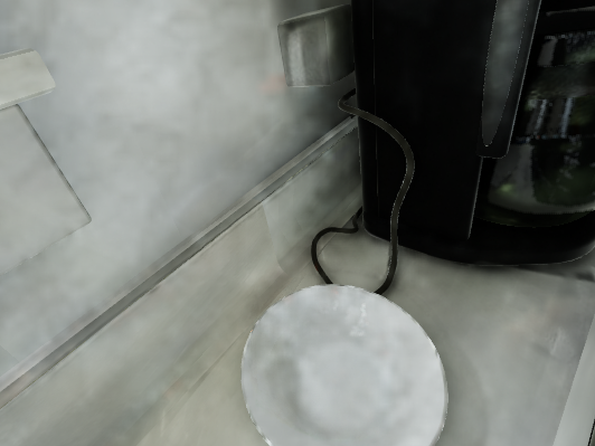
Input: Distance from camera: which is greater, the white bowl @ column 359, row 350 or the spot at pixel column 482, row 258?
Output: The spot at pixel column 482, row 258
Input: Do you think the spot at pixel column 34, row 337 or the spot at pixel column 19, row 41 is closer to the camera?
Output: The spot at pixel column 19, row 41
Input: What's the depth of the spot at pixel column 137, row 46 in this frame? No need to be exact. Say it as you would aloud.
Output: Seven inches
